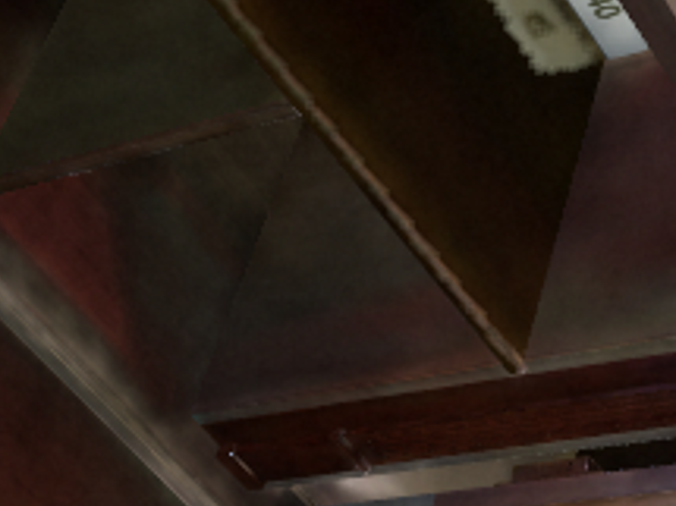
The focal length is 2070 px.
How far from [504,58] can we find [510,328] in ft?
0.280

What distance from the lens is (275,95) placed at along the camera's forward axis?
55.9cm

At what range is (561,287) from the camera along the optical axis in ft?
2.055

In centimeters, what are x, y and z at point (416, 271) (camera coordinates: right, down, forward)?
(2.5, 0.6, 67.1)

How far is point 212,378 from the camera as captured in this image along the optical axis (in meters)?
0.695

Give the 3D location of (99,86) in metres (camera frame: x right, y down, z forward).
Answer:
(-0.072, -0.050, 0.620)

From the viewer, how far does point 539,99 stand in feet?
2.129

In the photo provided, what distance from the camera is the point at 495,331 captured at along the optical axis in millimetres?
605

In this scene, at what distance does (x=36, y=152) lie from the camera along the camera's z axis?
0.615 metres

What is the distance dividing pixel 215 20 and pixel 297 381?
12.8 centimetres

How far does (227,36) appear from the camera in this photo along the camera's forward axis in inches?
23.46

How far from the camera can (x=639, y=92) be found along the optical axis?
66.8cm

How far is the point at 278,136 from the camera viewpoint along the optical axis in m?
0.755

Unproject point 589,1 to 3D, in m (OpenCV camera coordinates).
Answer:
(0.081, -0.081, 0.668)
